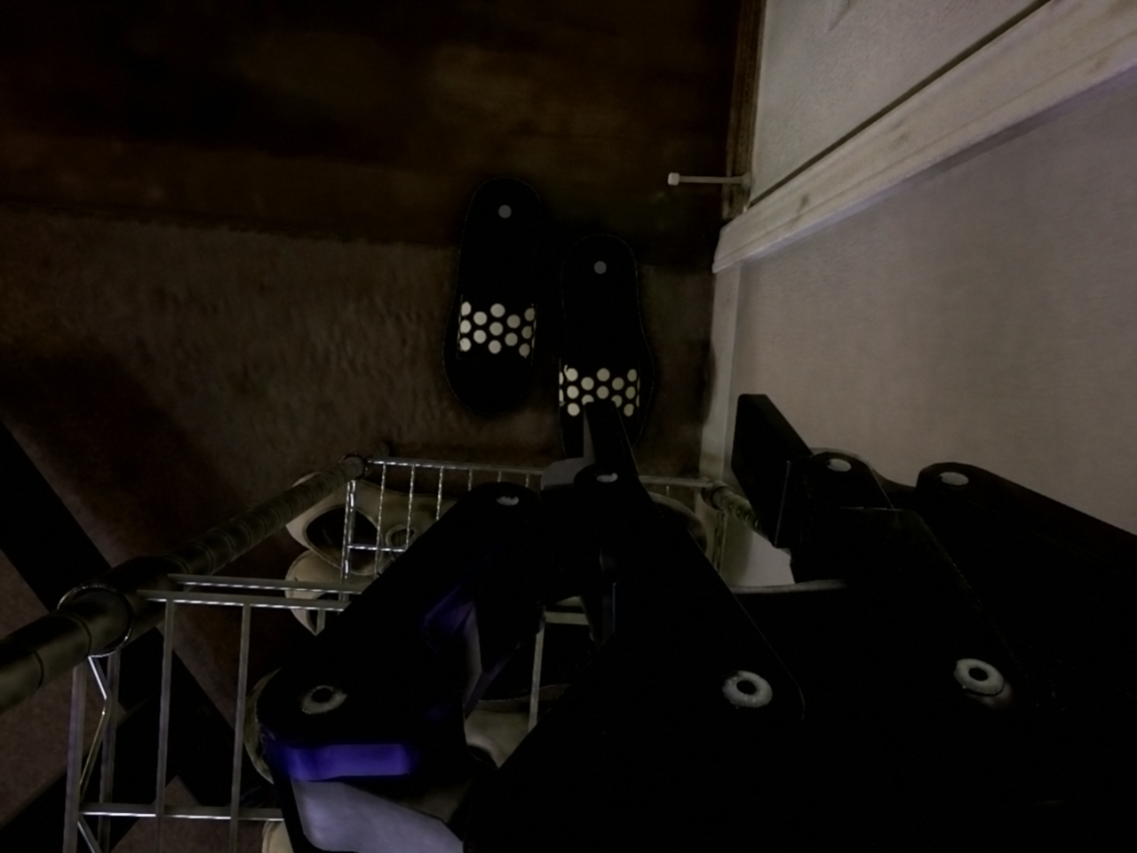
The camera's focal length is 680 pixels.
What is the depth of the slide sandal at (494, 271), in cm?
81.5
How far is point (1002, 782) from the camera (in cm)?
6.9
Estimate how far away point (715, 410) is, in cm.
83.2
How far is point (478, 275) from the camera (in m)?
0.82
